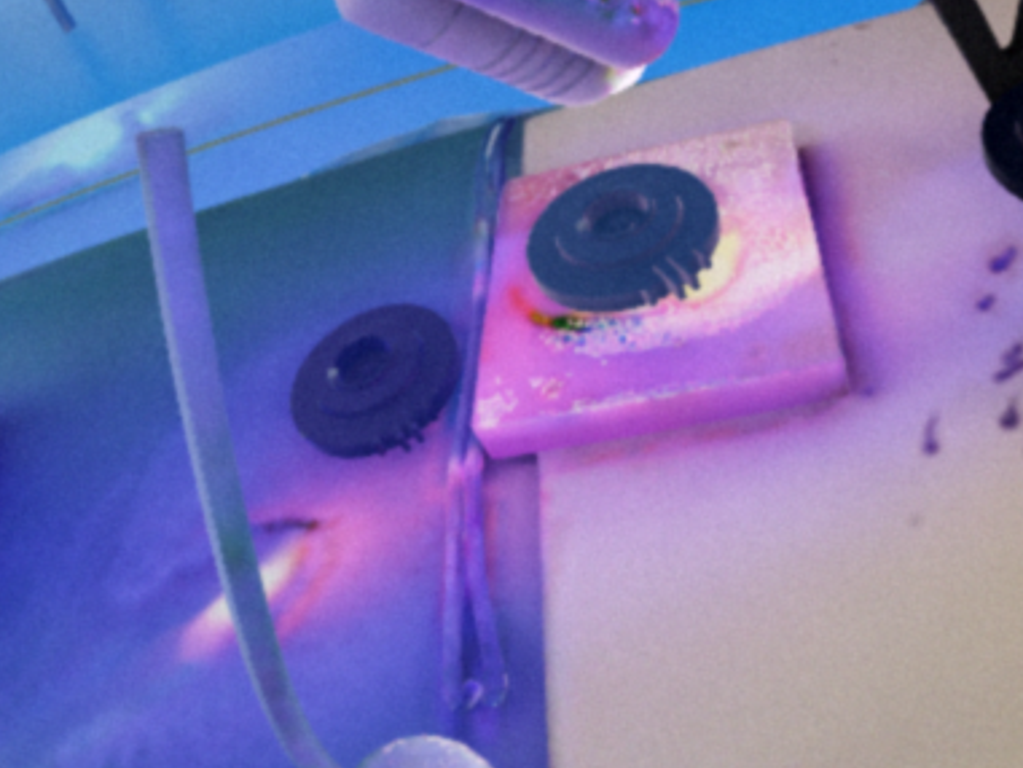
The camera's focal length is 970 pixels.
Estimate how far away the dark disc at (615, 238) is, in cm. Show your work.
Real size ≈ 5.4 cm
Opposite edges: (526, 256), (721, 219)
Apparent size = √((721 - 526)² + (256 - 219)²) = 198 px
Distance = focal length × real size / apparent size = 970 × 5.4 / 198 = 26.5 cm
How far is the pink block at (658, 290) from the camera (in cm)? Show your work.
Real size ≈ 9.1 cm
Opposite edges: (483, 328), (818, 256)
Apparent size = √((818 - 483)² + (328 - 256)²) = 343 px
Distance = focal length × real size / apparent size = 970 × 9.1 / 343 = 25.7 cm
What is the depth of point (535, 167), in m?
0.328
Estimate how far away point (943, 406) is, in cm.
21.6
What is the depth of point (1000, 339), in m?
0.224
